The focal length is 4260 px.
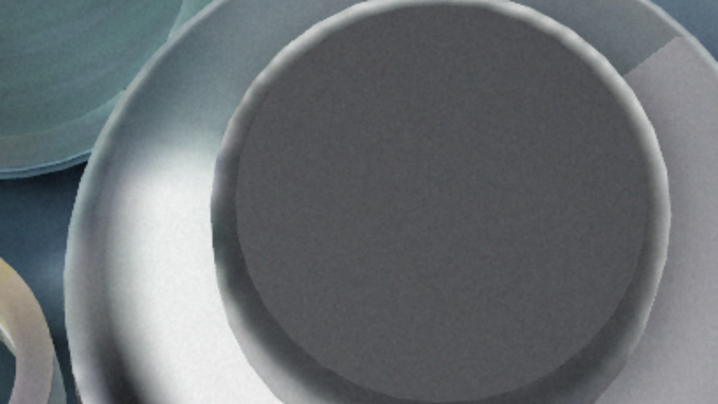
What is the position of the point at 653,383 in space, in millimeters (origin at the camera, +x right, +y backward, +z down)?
(46, -664, 28)

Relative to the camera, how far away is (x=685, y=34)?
0.70m

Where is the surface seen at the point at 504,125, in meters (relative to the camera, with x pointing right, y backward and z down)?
(0.022, -0.645, -0.012)

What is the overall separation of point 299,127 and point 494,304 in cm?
4.0

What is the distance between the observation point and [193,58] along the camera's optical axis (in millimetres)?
684

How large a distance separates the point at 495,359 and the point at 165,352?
6.1 cm

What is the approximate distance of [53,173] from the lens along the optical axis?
2.862ft

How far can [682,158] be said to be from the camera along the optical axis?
67.5cm

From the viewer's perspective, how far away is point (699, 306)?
66.9 cm

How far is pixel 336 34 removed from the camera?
648mm

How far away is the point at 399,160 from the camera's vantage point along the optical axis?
64.3cm

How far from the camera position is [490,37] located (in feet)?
2.13

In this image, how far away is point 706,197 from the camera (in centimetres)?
67.4

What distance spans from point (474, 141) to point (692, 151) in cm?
4.8

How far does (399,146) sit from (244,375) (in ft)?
0.15

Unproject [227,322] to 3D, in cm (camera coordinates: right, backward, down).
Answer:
(-2.1, -66.4, 1.9)

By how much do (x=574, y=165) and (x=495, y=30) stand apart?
2.4 centimetres

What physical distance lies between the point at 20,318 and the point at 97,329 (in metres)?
0.15
